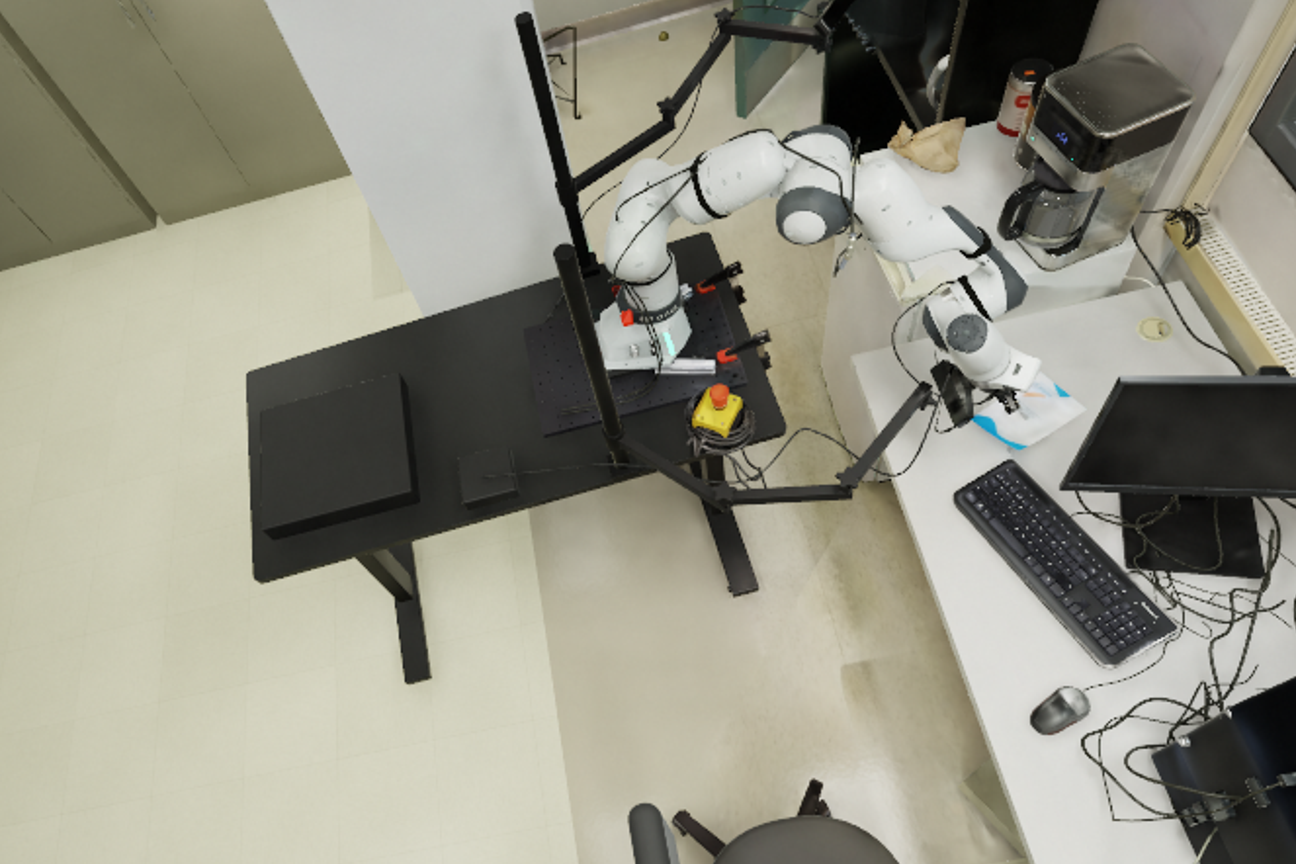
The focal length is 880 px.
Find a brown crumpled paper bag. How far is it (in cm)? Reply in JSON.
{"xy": [939, 141], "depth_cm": 209.1}
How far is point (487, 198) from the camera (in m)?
2.113
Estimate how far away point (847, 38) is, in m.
2.898
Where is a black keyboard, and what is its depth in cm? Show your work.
Position in the image: (1123, 634)
Edge pixels: (1034, 594), (1091, 537)
Apparent span = sqrt((1091 - 1034)^2 + (594 - 537)^2) = 81 px
Actual span ≈ 16.7 cm
Depth = focal length * actual span / apparent span = 880 * 16.7 / 81 = 181.4 cm
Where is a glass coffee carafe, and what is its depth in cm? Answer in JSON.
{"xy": [1025, 212], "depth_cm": 185.7}
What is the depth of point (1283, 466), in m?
1.500
